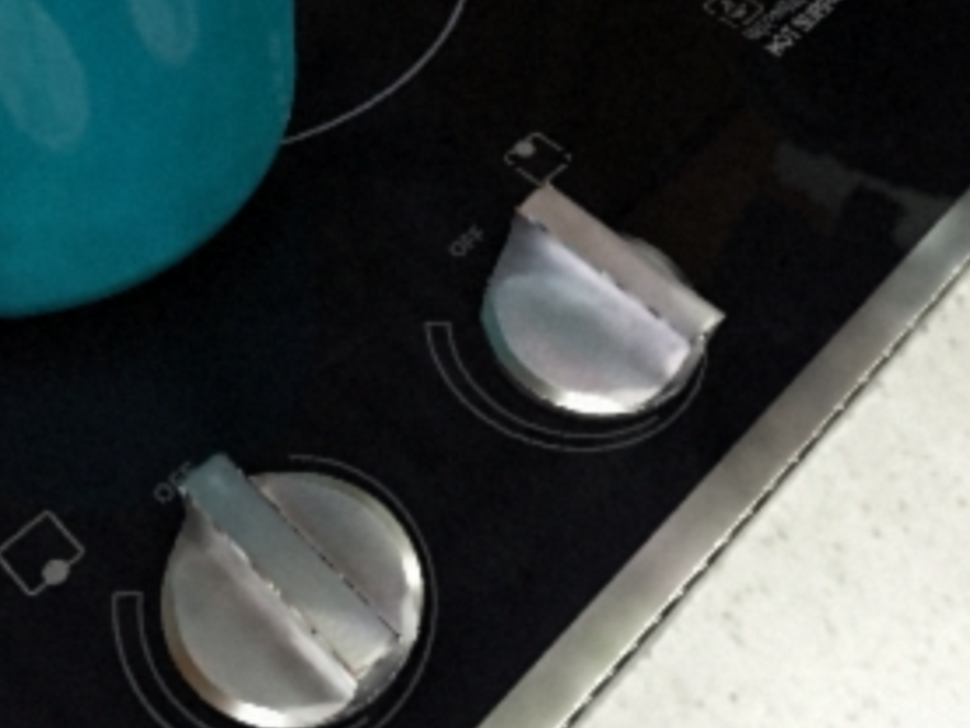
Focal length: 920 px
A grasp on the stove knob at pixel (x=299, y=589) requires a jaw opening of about 4 cm.
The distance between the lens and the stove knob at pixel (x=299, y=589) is 13 cm.
